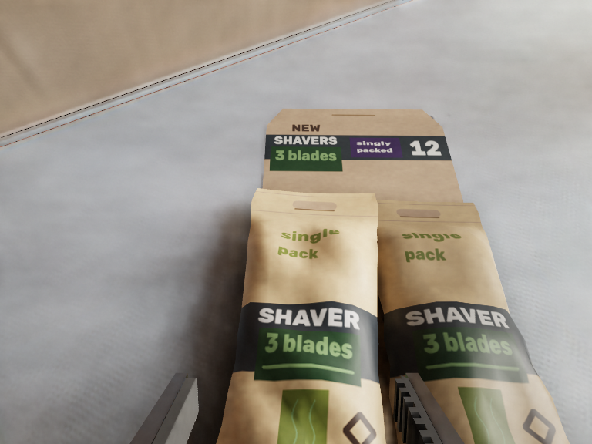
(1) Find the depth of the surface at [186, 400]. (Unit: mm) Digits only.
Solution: 94
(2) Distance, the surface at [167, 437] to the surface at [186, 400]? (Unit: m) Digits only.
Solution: 0.013
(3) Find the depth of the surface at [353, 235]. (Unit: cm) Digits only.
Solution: 16.4
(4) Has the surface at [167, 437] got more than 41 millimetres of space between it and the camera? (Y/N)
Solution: Y
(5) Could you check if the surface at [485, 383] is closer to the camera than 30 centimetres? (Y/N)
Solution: Y
